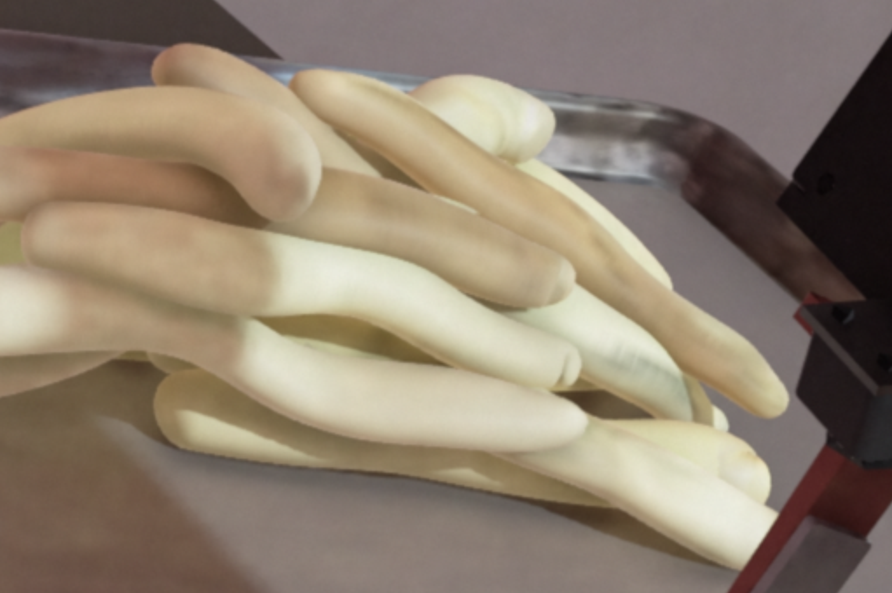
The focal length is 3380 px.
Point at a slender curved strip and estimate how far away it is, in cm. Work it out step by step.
Location: (638, 292)
Opposite edges: (317, 69), (787, 396)
Size in pixels = √((787 − 317)² + (396 − 69)²) = 573 px
True size ≈ 15.5 cm
Depth = focal length × true size ÷ size in pixels = 3380 × 15.5 ÷ 573 = 91.4 cm
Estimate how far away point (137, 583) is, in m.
0.791
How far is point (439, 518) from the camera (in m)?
0.870
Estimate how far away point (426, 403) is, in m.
0.847
